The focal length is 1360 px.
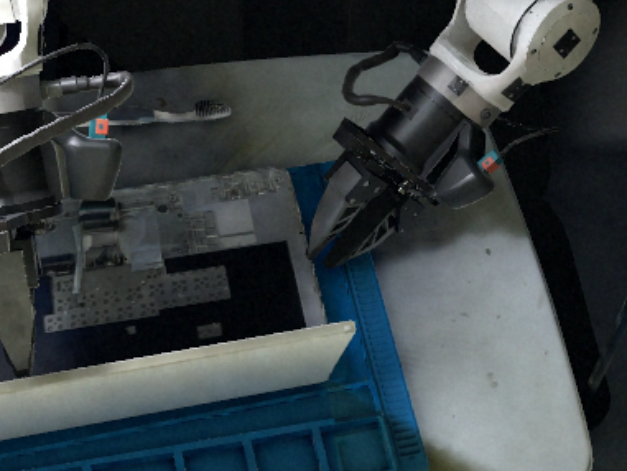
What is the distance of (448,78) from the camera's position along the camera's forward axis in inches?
41.64

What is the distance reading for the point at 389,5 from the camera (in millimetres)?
2228

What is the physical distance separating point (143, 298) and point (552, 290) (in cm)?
91.5

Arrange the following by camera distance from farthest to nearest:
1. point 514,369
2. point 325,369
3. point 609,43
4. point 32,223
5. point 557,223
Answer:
1. point 609,43
2. point 557,223
3. point 514,369
4. point 325,369
5. point 32,223

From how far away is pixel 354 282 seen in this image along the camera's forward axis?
114.3 centimetres

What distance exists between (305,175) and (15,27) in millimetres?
547

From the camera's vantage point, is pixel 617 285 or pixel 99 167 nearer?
pixel 99 167

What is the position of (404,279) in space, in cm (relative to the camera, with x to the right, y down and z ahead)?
(7.7, 3.7, 115.1)

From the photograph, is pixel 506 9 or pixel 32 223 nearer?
pixel 32 223

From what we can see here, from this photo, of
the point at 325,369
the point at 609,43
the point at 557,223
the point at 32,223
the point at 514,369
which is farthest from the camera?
the point at 609,43

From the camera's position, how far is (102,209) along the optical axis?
44.61 inches

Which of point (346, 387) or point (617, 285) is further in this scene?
point (617, 285)

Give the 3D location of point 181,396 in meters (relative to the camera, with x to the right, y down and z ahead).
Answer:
(-0.098, 0.120, 1.024)

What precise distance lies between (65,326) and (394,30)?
122.7 centimetres

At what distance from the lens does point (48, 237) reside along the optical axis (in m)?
1.134

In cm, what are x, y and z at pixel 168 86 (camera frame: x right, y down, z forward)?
(-13.2, -13.6, 125.0)

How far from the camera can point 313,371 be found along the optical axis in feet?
3.387

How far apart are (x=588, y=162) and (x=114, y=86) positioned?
133.0 centimetres

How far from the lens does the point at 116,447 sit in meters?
1.061

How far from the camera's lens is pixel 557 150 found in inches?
82.08

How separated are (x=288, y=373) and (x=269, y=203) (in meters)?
0.198

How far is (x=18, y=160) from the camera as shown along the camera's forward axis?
0.835 metres

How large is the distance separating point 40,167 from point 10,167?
22 mm
